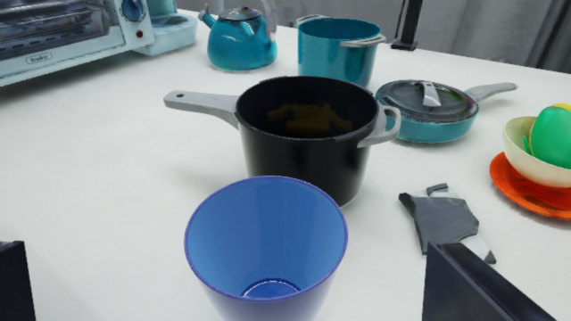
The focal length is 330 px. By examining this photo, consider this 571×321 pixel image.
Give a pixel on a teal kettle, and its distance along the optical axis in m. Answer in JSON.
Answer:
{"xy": [241, 38], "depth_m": 0.517}

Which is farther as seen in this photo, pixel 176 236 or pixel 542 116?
pixel 542 116

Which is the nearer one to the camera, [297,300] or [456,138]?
[297,300]

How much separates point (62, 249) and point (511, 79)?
607 mm

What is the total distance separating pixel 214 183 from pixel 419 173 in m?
0.197

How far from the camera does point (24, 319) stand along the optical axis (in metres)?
0.070

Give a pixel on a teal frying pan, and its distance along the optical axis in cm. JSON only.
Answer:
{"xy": [408, 127], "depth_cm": 35.2}

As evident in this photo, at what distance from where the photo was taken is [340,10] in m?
1.154

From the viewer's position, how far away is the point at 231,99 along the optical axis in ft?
0.947

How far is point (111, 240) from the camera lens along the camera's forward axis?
25.6cm

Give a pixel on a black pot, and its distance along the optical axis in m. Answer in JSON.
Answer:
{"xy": [302, 116], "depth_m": 0.334}

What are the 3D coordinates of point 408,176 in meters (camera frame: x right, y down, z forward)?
(0.117, 0.016, 0.317)

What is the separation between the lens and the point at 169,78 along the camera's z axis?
52.2 centimetres

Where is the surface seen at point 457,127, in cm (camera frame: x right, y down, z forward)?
(18.0, -3.4, 34.7)

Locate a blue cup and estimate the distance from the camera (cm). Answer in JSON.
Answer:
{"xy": [278, 226], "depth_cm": 20.7}

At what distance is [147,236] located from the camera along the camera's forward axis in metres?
0.258

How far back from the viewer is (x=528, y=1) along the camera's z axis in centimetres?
78.3

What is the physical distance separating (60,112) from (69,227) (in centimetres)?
23.1

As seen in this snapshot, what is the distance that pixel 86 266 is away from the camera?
0.237 m

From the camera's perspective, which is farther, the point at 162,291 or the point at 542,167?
the point at 542,167

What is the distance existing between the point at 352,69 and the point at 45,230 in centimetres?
36.9
